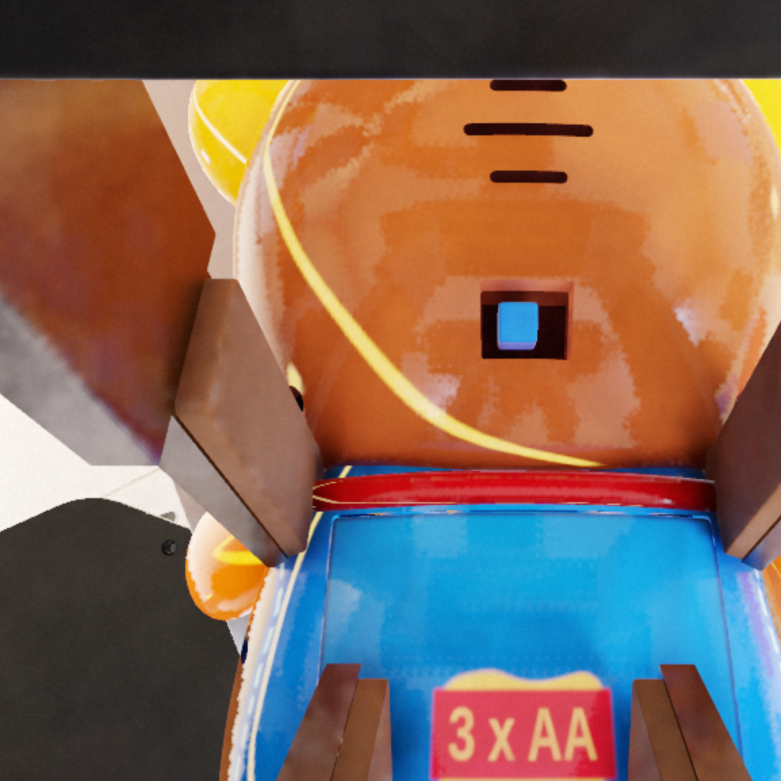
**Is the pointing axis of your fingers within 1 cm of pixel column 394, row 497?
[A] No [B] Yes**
A

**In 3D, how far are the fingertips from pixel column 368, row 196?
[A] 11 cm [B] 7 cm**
B

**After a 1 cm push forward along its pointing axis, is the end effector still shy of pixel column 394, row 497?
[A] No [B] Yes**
B

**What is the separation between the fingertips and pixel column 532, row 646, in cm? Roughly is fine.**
1 cm

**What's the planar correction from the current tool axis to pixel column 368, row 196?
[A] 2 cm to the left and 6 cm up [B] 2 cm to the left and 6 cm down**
A

